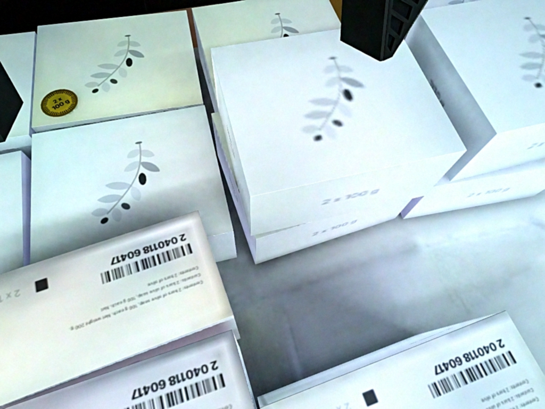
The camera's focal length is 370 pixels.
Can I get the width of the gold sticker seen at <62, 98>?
21 mm.
